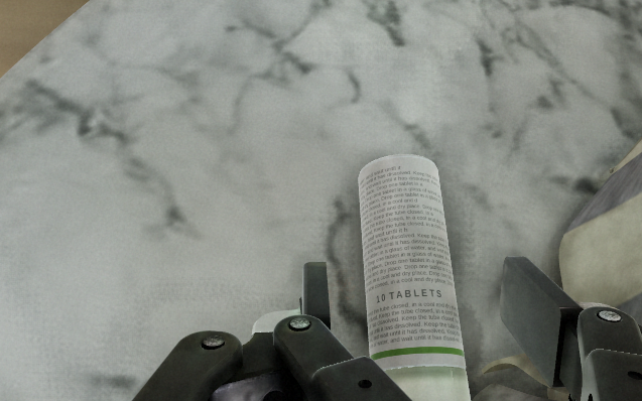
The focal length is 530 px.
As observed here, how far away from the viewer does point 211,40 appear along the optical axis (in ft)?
0.769

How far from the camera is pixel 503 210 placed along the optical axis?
0.201 m

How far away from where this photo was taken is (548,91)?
224 millimetres

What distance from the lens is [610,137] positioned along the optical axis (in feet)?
0.706

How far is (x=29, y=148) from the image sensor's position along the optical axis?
8.30 inches

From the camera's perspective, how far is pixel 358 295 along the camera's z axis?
0.614 ft

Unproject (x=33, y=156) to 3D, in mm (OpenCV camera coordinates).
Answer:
(-114, -17, 209)

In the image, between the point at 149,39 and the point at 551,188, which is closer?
the point at 551,188

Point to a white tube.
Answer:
(411,210)

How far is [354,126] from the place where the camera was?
0.710 ft

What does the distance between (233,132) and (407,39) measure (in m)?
0.089

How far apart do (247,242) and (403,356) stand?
2.90 inches

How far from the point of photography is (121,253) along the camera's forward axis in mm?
193

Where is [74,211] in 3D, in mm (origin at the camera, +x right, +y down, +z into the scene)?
(-94, 4, 200)

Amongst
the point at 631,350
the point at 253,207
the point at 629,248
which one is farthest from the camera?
the point at 253,207

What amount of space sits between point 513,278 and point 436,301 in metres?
0.023

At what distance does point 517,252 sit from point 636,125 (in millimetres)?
80

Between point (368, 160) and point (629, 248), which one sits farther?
point (368, 160)
